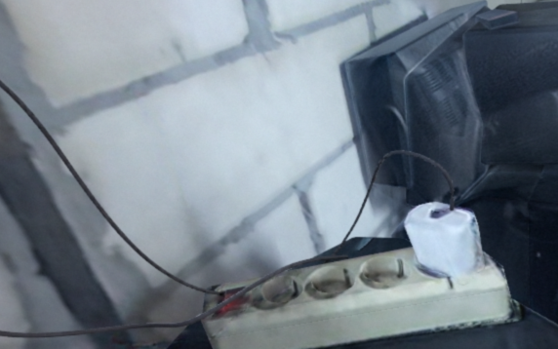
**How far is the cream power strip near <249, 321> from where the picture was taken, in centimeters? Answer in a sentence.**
The distance from the camera to the cream power strip near <249, 321> is 29.5 cm.

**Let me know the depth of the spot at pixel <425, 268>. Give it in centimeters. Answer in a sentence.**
The depth of the spot at pixel <425, 268> is 28.6 cm.

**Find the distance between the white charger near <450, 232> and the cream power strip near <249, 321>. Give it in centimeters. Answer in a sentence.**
In the real scene, the white charger near <450, 232> and the cream power strip near <249, 321> are separated by 16.6 cm, point to point.

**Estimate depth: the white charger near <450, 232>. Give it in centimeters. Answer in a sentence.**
By my estimate, the white charger near <450, 232> is 25.8 cm from the camera.

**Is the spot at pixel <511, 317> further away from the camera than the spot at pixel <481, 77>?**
no

